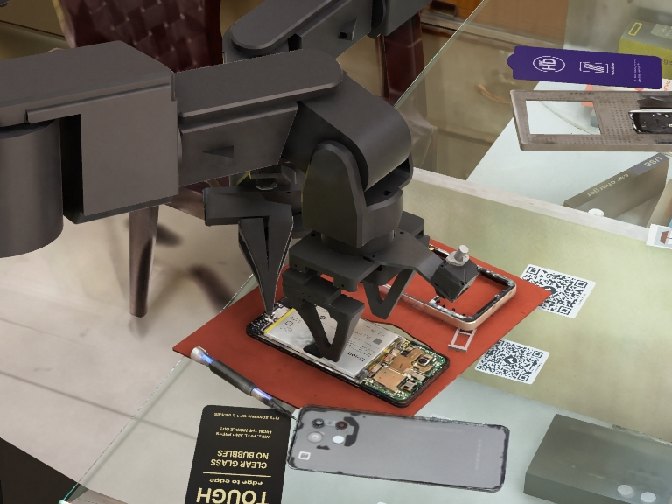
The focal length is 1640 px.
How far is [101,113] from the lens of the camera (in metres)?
1.105

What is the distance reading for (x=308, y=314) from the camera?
4.257 feet

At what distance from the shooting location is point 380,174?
1226mm

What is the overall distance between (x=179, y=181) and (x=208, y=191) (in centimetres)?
16.7

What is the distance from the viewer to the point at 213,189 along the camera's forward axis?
136.4 centimetres

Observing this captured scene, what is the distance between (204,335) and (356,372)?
0.454ft

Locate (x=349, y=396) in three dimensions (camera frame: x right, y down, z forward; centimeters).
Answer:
(1.1, 11.6, 131.0)

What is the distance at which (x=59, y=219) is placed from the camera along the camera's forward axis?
1.125 m

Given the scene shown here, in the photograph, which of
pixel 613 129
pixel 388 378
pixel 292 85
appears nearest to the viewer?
pixel 292 85

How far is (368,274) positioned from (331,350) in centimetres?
8.7

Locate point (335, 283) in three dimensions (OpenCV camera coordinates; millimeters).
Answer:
(0, 24, 1254)

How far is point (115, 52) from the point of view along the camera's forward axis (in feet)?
3.810

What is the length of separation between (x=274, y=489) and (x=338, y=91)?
0.990 feet

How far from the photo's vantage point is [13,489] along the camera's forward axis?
91.48 inches

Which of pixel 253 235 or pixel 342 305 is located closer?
pixel 342 305

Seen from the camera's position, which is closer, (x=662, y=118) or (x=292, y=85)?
(x=292, y=85)

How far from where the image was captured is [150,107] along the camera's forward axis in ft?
3.692
